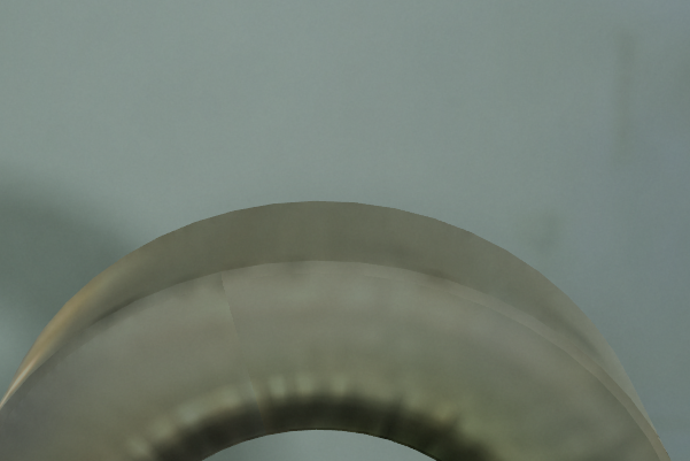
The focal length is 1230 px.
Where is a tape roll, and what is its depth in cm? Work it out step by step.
Pixel: (583, 436)
Endpoints: (7, 390), (636, 390)
Span in the image = 636 - 7 = 629 px
Actual span: about 4.2 cm
Depth = focal length * actual span / span in the image = 1230 * 4.2 / 629 = 8.2 cm
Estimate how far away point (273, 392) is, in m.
0.082
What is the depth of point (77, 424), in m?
0.083
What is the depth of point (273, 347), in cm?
8.1
